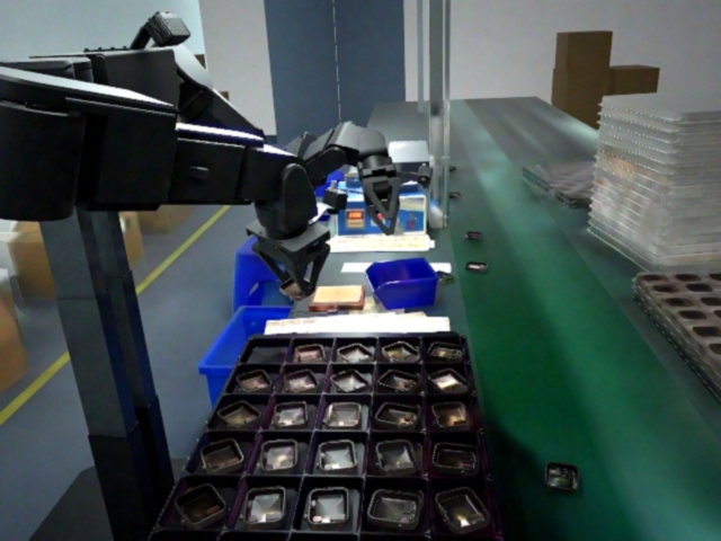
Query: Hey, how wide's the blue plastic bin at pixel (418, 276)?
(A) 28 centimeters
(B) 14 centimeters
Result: B
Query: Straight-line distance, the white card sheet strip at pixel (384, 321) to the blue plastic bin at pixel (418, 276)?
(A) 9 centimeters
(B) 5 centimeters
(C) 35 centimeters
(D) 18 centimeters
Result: D
